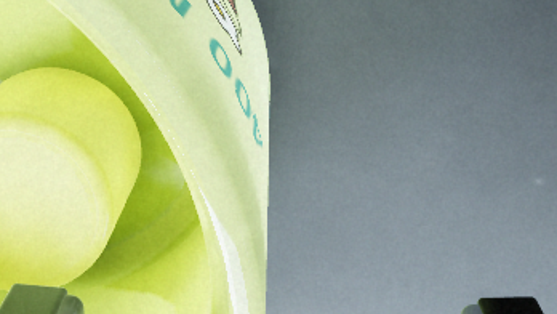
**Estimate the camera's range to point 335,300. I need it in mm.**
182 mm

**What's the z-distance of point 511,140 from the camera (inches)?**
6.7 in

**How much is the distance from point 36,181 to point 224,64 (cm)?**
5.1 cm

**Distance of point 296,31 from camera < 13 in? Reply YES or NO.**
YES

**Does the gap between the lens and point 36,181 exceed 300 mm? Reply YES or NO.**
NO

